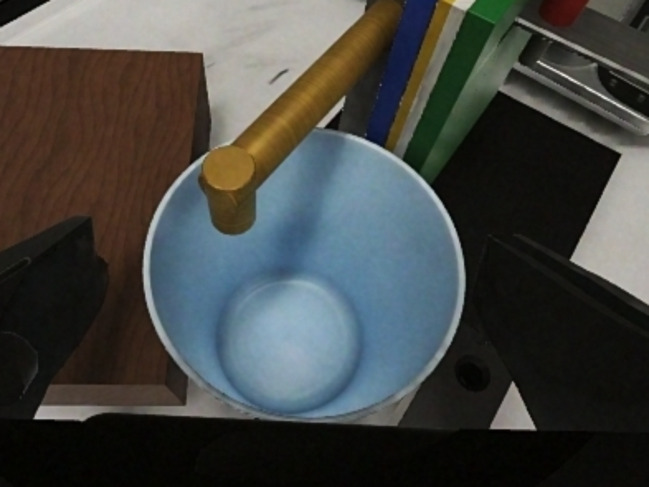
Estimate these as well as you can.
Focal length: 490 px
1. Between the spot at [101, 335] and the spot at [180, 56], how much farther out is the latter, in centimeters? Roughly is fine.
5
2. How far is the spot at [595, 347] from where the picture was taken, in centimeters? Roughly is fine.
9
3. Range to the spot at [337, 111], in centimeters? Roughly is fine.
24
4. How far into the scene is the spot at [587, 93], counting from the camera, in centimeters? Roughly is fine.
24
